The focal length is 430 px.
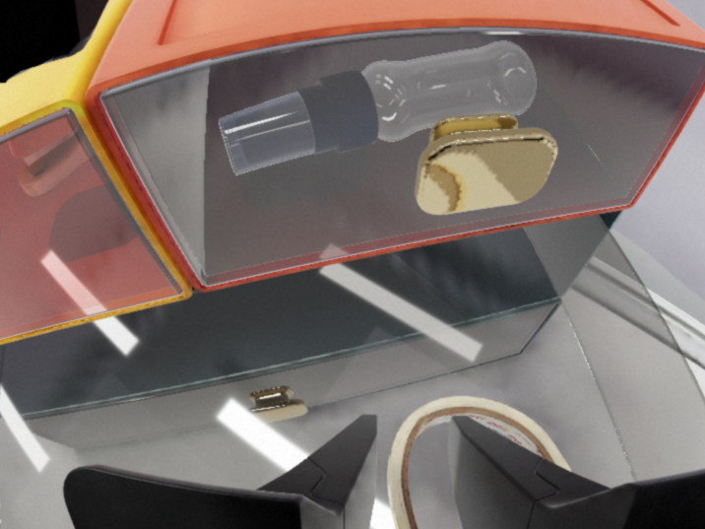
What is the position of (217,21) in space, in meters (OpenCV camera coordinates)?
(-0.030, -0.052, 0.080)

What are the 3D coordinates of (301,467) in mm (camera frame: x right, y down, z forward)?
(-9, 35, 69)

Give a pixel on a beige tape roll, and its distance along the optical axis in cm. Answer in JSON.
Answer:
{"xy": [503, 418], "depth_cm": 15.9}

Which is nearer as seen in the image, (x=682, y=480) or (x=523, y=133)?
(x=682, y=480)

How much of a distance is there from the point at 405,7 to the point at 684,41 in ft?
0.253

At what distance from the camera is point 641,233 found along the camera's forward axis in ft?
1.070

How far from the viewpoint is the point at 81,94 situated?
70 millimetres

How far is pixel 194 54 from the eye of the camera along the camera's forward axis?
0.069 m

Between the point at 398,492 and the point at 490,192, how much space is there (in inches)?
4.45

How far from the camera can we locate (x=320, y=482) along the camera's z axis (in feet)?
0.208

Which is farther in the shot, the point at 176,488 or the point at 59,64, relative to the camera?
the point at 59,64

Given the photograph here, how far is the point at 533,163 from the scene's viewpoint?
94 mm

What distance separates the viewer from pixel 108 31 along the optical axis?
0.085 meters

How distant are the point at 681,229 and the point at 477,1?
1.073 ft

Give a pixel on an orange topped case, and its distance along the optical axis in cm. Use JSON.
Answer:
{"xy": [341, 52], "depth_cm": 7.6}

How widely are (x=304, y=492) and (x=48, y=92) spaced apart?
89 mm

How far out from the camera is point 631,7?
92 millimetres

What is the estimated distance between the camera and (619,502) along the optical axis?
0.035 metres

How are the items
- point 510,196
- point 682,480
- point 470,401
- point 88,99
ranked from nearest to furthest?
point 682,480 → point 88,99 → point 510,196 → point 470,401
